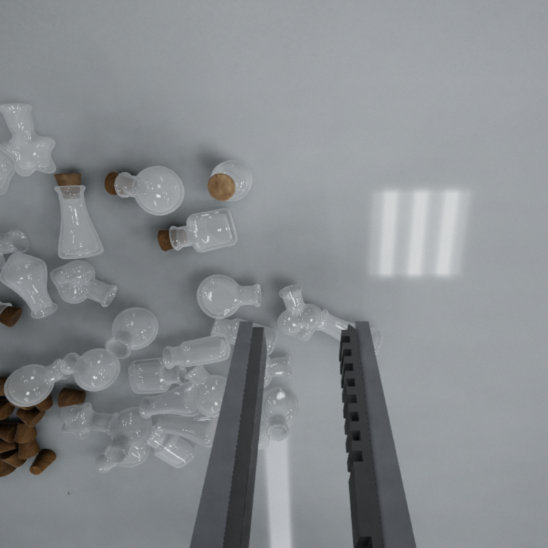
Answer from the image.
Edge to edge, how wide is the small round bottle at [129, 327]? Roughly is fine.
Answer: 2 centimetres, roughly.
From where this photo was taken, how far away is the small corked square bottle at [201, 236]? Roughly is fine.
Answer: About 15 centimetres.
